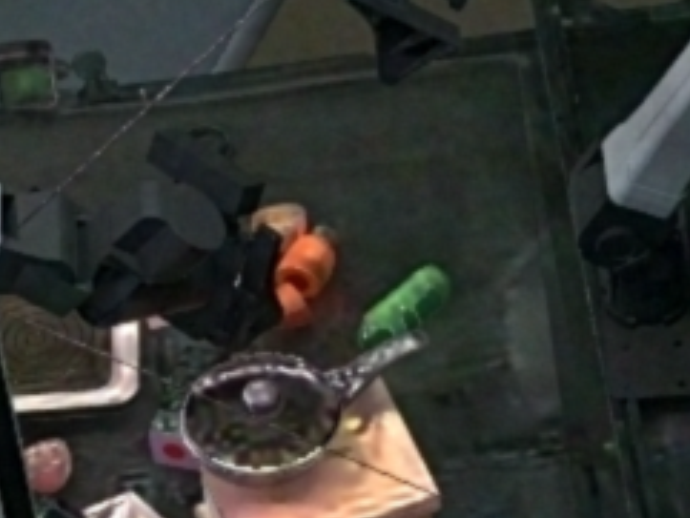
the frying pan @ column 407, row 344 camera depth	3.86 meters
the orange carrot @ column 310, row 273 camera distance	4.05 meters
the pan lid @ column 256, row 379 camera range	3.80 meters
